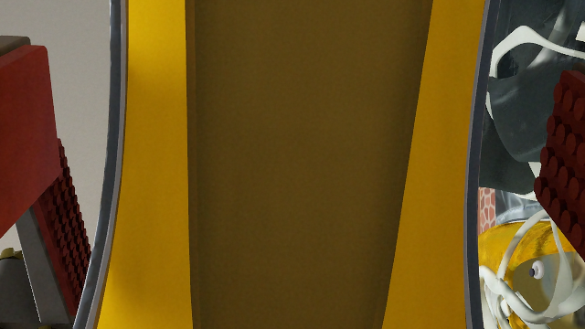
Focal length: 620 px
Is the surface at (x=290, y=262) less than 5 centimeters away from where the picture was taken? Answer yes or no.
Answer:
no
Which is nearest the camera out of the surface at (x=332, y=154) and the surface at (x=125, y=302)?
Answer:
the surface at (x=125, y=302)
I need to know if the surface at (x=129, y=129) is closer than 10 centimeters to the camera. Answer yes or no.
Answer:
yes
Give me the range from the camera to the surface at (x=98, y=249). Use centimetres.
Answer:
8.9 centimeters
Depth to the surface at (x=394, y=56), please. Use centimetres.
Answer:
9.2 centimeters
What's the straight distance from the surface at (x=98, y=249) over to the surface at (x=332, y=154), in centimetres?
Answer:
3.7 centimeters
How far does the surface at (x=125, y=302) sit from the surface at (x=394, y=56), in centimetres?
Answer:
5.2 centimeters
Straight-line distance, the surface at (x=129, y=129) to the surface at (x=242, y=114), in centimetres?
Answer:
2.0 centimeters
